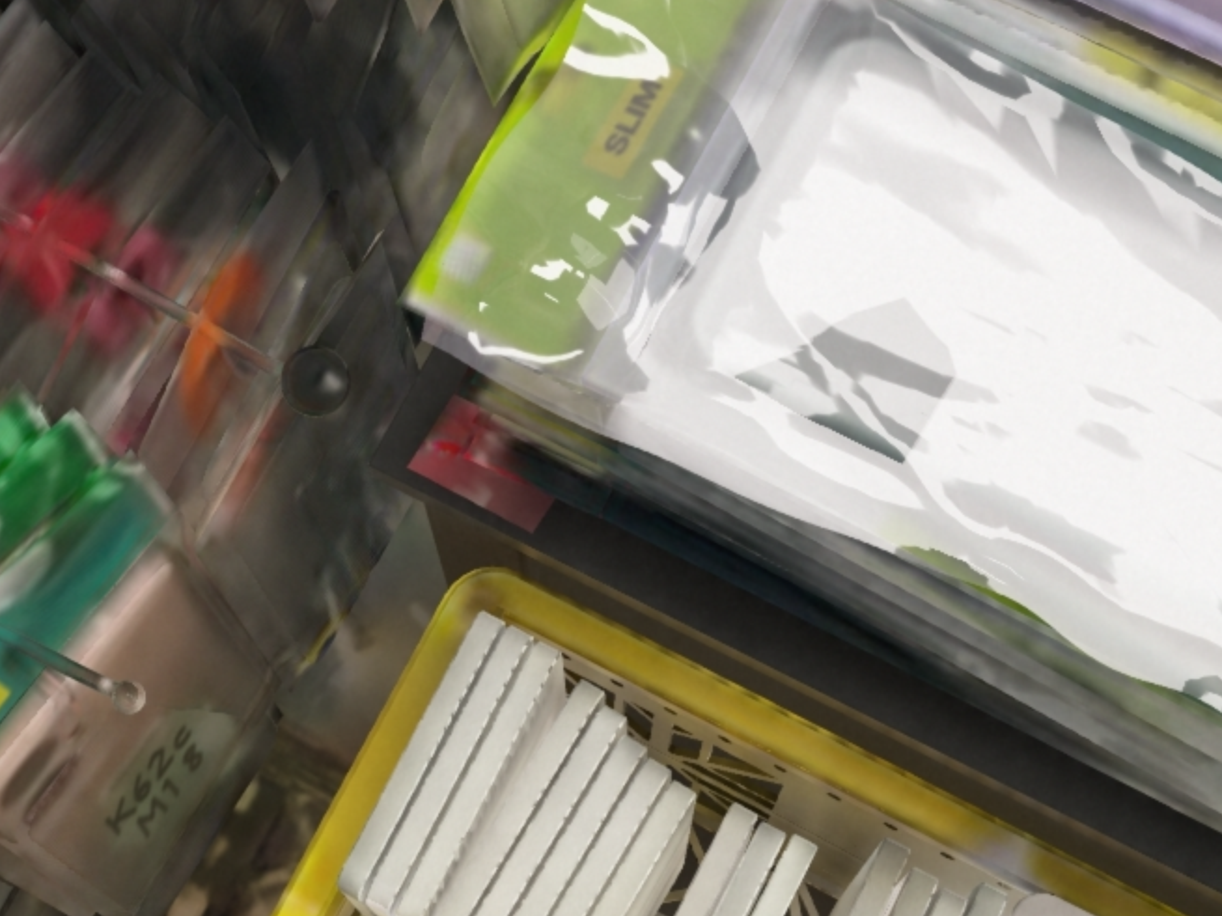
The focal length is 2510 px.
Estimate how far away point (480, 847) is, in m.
0.577
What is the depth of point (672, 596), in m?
0.602
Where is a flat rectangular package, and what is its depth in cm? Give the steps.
Pixel: (743, 249)
Edges: (906, 559), (1130, 130)
Apparent size = sqrt((1130 - 906)^2 + (559 - 130)^2) = 484 px
Real size ≈ 9.3 cm
Depth = focal length * real size / apparent size = 2510 * 9.3 / 484 = 48.2 cm
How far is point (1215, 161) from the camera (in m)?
0.482
